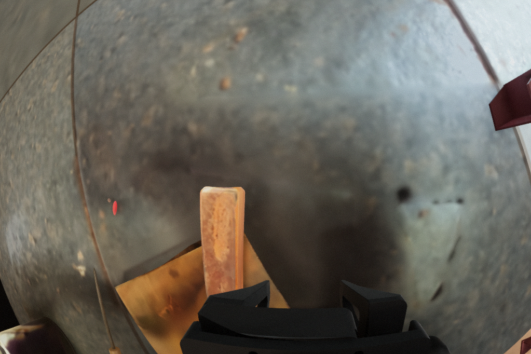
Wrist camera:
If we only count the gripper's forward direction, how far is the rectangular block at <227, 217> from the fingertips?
79 millimeters
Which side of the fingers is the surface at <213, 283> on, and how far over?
99 millimeters to the left
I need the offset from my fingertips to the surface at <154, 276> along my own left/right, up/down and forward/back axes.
195 millimeters to the left, then 64 millimeters down, then 95 millimeters forward
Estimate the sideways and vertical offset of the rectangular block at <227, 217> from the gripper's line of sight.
80 millimeters to the left, then 32 millimeters up
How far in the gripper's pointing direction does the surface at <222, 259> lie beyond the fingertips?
73 millimeters
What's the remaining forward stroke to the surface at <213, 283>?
69 millimeters
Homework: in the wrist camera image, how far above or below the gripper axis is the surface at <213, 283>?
44 millimeters down
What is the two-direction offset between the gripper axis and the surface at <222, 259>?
87 millimeters to the left, then 14 millimeters down
